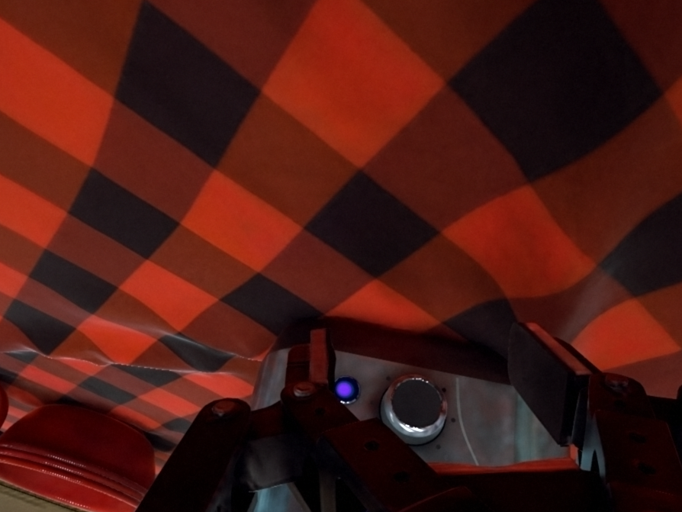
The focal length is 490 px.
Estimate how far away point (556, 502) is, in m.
0.084
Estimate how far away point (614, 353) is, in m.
0.216
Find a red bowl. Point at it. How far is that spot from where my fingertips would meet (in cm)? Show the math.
Where the fingertips would meet: pixel (417, 346), depth ~ 16.8 cm
Red bowl: pixel (43, 435), depth ~ 40.9 cm
Forward = object depth - fingertip depth = 40.9 - 16.8 = 24.1 cm
Right of the fingertips ~ -26.4 cm
Down from the fingertips ~ 11.0 cm
Straight-line distance = sqrt(forward**2 + right**2 + down**2) = sqrt(24.1**2 + (-26.4)**2 + 11.0**2) = 37.4 cm
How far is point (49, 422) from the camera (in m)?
0.420
